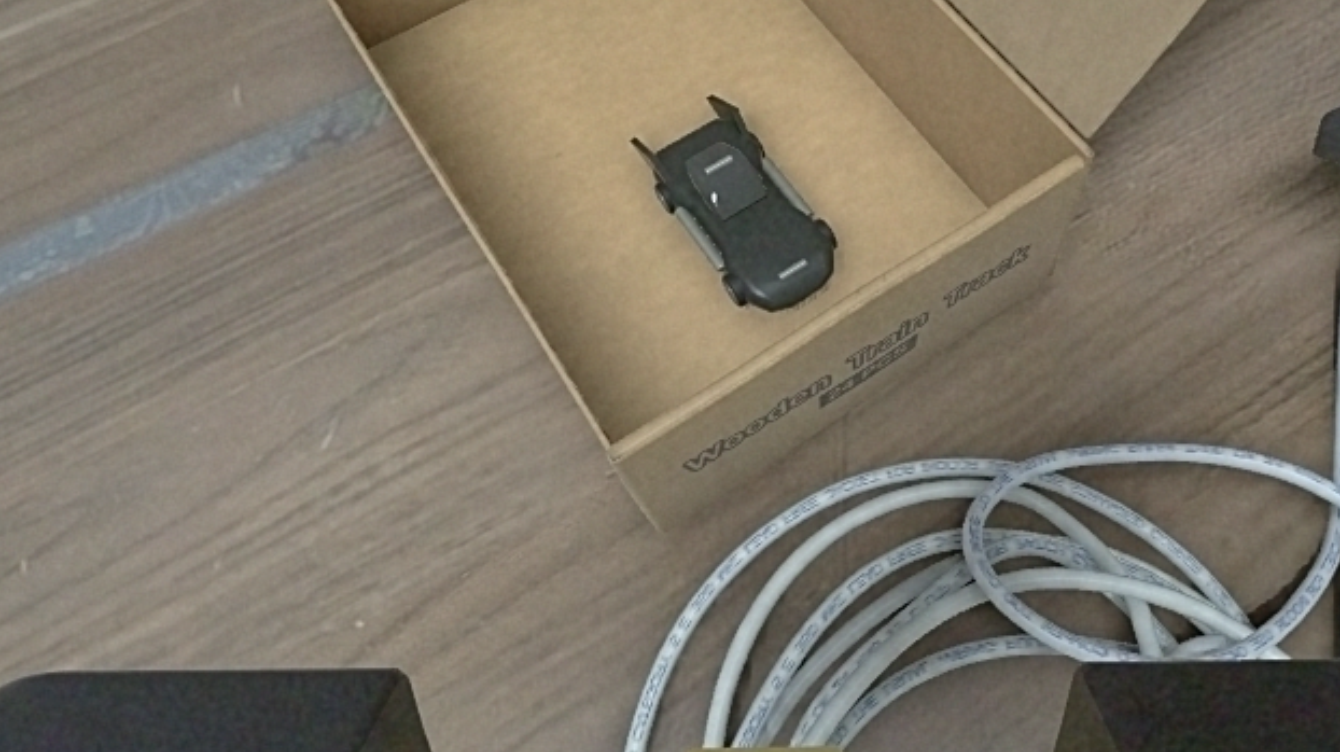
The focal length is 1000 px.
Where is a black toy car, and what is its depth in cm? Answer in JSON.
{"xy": [722, 182], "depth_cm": 29.7}
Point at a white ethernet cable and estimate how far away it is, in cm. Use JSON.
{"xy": [942, 582], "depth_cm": 25.0}
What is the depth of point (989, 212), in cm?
23.9
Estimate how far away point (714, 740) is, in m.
0.240
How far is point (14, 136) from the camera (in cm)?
33.3
